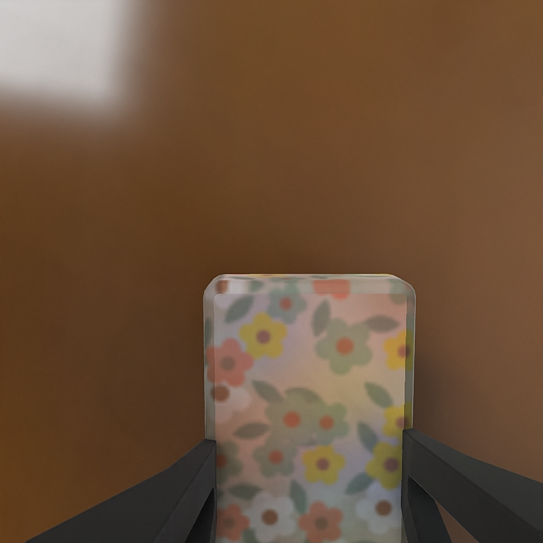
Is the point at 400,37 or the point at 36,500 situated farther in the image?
the point at 36,500

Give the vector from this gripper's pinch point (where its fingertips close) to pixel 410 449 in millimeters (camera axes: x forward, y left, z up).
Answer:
(-18, -24, 6)

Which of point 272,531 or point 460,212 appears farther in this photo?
point 460,212

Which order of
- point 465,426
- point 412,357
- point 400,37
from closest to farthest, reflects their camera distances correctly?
point 412,357 < point 400,37 < point 465,426

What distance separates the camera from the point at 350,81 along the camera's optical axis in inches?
9.45

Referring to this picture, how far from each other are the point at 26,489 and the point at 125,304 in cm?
9.6

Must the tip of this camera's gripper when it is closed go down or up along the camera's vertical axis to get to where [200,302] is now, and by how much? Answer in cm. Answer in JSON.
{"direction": "up", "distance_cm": 3.5}

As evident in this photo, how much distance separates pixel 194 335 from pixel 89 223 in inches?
2.57

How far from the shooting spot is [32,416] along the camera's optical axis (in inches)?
10.04

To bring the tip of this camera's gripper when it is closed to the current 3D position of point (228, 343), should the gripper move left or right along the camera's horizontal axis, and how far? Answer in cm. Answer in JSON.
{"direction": "left", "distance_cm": 2.0}

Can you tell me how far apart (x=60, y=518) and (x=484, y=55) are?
0.273 metres

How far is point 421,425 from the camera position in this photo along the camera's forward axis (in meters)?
0.258

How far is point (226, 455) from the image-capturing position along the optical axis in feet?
0.485

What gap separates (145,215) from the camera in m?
0.245

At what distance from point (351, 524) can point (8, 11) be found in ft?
0.756

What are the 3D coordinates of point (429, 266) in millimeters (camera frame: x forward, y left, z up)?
(250, -68, 2)

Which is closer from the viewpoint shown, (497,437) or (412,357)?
(412,357)

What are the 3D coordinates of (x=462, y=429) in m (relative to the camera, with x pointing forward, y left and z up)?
(0.258, -0.085, -0.071)

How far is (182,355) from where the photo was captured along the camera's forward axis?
0.829 ft

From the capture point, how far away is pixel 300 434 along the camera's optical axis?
0.147m

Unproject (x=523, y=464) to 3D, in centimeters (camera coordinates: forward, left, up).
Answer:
(26.1, -11.4, -8.7)

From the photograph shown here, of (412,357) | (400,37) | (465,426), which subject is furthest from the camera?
(465,426)

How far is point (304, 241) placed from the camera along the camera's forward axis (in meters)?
0.248

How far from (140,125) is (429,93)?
4.77 inches

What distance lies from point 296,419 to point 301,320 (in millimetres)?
26

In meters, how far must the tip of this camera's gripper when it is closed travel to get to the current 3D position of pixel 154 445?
0.122

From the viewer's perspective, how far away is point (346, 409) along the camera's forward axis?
147 millimetres
